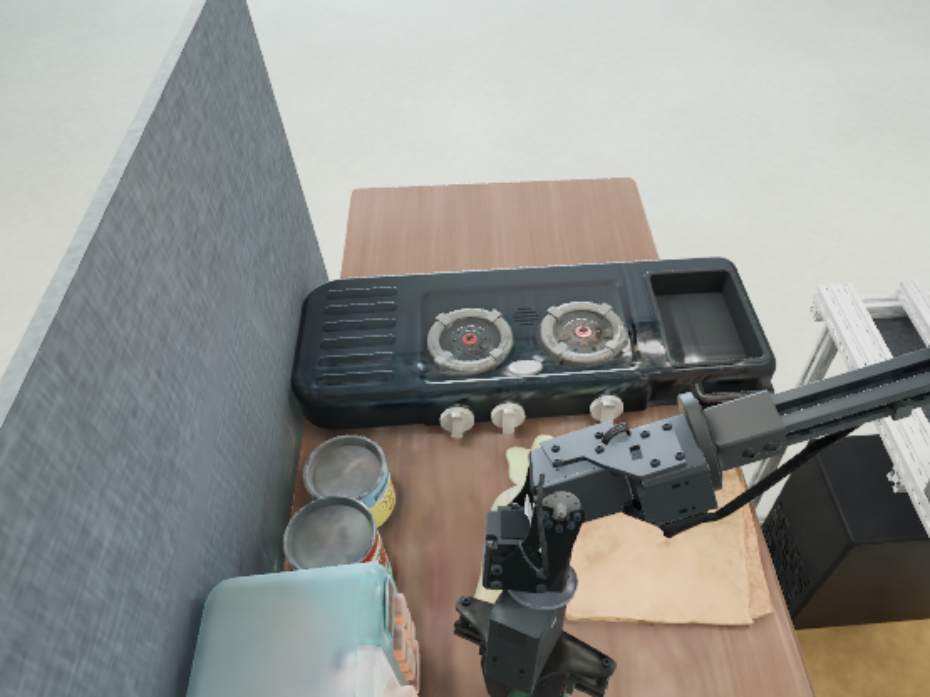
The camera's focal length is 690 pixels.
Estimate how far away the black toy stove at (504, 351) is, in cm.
67.8
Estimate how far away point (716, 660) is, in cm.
52.9
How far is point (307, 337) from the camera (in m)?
0.678
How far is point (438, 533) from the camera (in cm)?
59.4
